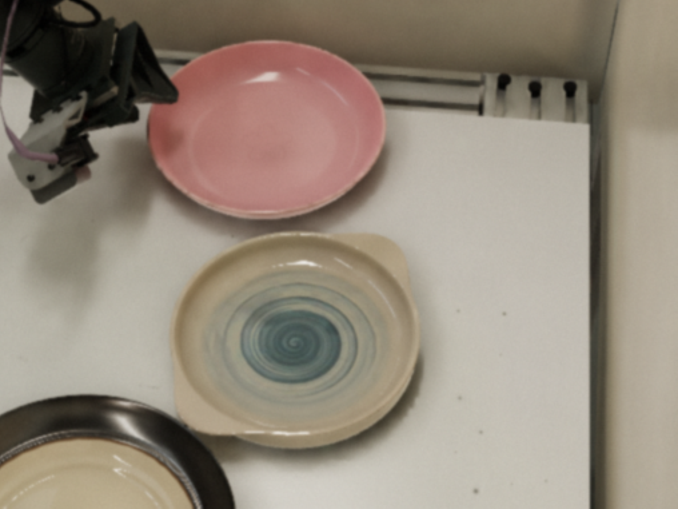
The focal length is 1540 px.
### The pink dish at (275, 99) and the beige shallow dish at (302, 353): which of them is farther from the lens?
The pink dish.

### Estimate the beige shallow dish at (302, 353)'s real width, not how big it looks in the image.
About 0.6 ft.

### How broad is the pink dish at (275, 99)?
About 0.7 ft.

